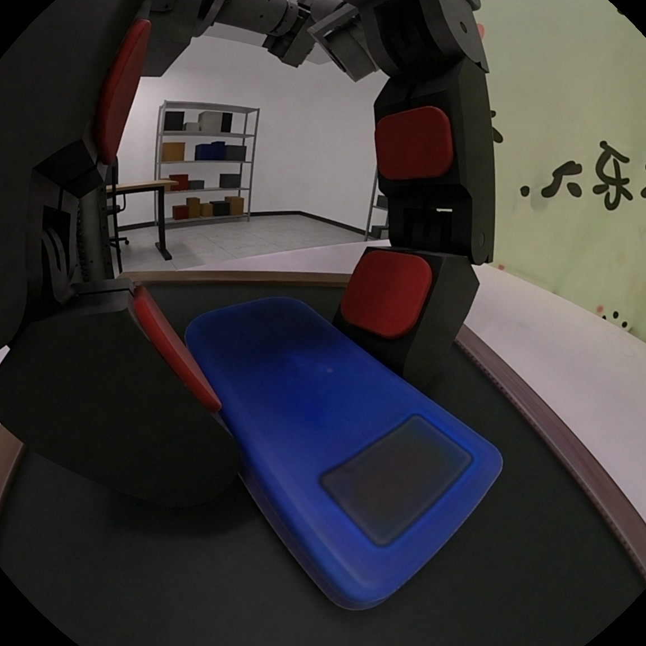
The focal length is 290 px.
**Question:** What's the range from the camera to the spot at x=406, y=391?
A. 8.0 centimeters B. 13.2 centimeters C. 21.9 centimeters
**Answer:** A. 8.0 centimeters

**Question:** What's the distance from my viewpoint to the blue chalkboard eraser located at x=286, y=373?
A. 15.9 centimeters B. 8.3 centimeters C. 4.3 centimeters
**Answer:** B. 8.3 centimeters

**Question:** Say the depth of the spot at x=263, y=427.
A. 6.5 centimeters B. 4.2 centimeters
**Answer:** A. 6.5 centimeters

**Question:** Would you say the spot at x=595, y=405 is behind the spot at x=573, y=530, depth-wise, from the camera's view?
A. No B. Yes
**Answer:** B. Yes

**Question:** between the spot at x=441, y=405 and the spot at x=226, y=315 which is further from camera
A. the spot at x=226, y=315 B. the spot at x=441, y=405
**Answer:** B. the spot at x=441, y=405

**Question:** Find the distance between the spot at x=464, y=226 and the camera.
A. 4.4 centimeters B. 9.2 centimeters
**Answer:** B. 9.2 centimeters

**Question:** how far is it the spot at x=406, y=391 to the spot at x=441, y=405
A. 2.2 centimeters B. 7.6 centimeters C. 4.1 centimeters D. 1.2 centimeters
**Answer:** B. 7.6 centimeters

